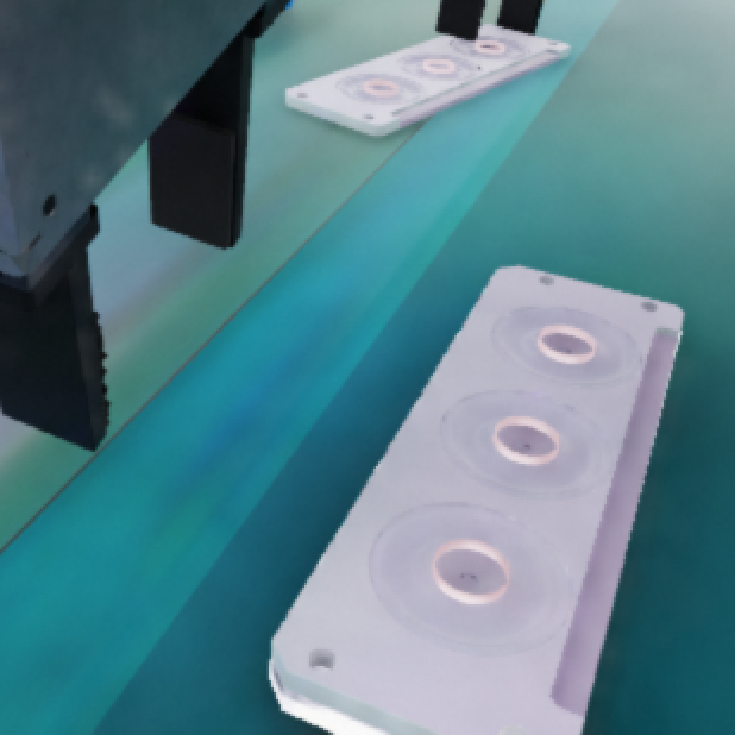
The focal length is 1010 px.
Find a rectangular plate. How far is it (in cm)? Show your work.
Location: (505, 593)
Endpoints: (368, 478), (627, 542)
Size in pixels = sqrt((627 - 368)**2 + (542 - 478)**2) = 267 px
True size ~ 7.6 cm
Depth = focal length * true size / size in pixels = 1010 * 7.6 / 267 = 28.7 cm
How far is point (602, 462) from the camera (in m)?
0.32
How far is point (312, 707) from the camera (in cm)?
24.1
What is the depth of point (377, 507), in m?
0.29
